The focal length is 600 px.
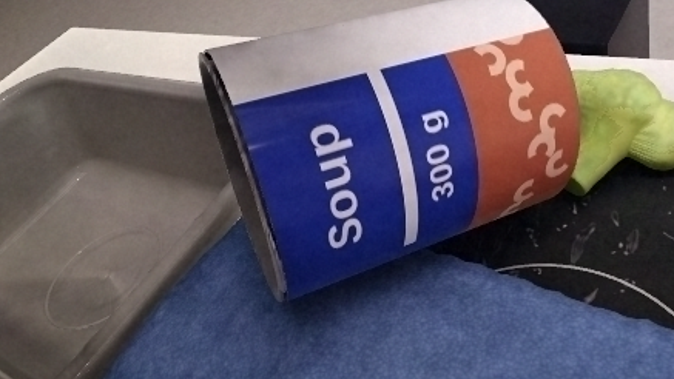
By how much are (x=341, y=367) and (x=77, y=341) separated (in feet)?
0.69

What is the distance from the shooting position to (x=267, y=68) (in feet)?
0.44

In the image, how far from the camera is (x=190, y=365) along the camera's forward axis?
17.3 centimetres

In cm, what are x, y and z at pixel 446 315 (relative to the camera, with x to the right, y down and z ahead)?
(2.7, 3.1, 14.8)

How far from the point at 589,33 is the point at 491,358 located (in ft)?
2.46

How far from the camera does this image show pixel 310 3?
1.98 metres

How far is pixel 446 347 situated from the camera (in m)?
0.14

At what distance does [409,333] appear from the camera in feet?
0.48

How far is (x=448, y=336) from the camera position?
14.4cm

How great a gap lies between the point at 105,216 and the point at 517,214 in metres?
0.28

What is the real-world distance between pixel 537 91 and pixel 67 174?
0.36 meters

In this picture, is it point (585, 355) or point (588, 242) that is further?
point (588, 242)

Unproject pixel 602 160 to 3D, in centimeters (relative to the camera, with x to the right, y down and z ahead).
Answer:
(7.7, -0.8, 16.8)

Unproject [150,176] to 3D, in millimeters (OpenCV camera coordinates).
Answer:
(-113, -8, 387)

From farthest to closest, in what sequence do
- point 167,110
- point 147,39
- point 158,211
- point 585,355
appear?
1. point 147,39
2. point 158,211
3. point 167,110
4. point 585,355

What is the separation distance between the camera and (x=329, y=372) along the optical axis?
14.9 centimetres

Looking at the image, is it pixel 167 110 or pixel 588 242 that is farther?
pixel 167 110

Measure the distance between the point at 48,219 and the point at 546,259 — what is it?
337mm

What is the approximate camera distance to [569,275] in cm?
16.0

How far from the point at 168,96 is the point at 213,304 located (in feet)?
0.55

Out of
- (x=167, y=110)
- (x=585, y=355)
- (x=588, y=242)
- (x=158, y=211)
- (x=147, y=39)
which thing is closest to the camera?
(x=585, y=355)

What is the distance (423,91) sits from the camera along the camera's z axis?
134 millimetres

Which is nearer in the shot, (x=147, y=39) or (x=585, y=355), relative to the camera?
(x=585, y=355)
